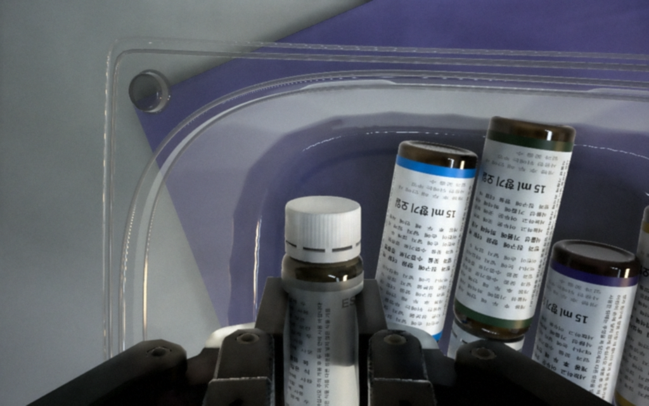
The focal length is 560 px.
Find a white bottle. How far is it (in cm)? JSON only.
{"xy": [421, 201], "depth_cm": 16.1}
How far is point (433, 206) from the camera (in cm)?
16.0
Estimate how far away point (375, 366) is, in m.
0.116
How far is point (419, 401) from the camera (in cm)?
9.8
